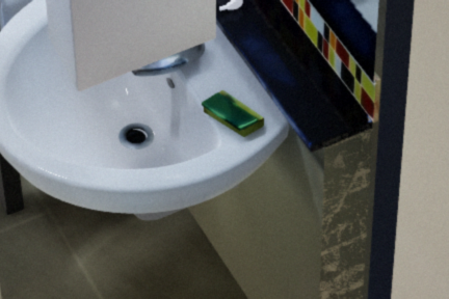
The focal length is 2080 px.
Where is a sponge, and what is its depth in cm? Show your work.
Location: (240, 120)
Opposite edges: (209, 98), (256, 129)
Apparent size = √((256 − 209)² + (129 − 98)²) = 56 px
Physical size ≈ 10.8 cm
Distance from the camera = focal length × physical size / apparent size = 2080 × 10.8 / 56 = 401.1 cm
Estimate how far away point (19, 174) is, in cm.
461.8
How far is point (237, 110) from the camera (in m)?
3.822
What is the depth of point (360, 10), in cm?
360.5
